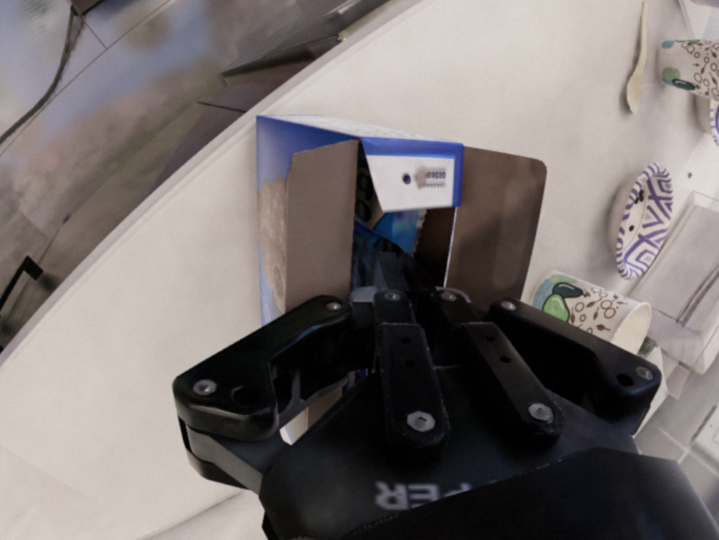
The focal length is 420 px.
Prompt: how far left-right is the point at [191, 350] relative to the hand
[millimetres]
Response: Left: 121 mm.

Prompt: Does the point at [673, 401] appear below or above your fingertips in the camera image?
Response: Below.

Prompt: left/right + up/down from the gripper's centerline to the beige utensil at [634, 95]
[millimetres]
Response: Right: 328 mm, up: 102 mm.

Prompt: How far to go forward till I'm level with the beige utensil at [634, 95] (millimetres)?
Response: 250 mm.

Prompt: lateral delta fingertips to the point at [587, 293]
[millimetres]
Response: Right: 226 mm.

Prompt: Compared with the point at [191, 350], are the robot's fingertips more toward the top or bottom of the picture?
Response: Top.

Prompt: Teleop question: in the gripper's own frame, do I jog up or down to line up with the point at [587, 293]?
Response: Down.

